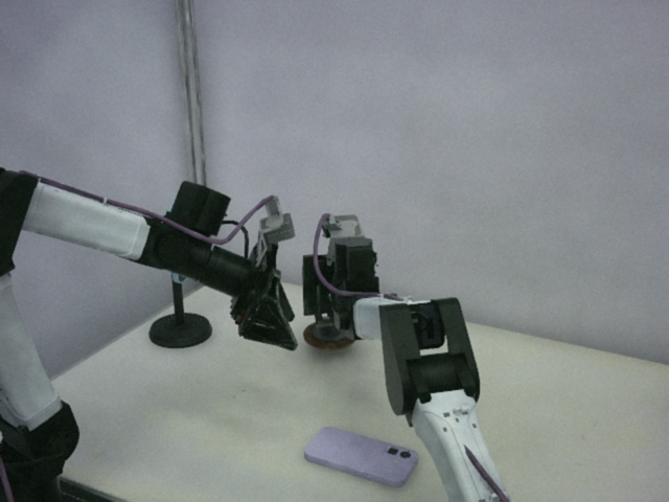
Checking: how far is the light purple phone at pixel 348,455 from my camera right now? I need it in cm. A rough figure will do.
111 cm
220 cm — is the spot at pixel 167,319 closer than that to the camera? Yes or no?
Yes
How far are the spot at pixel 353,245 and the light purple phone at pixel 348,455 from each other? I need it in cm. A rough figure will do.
30 cm
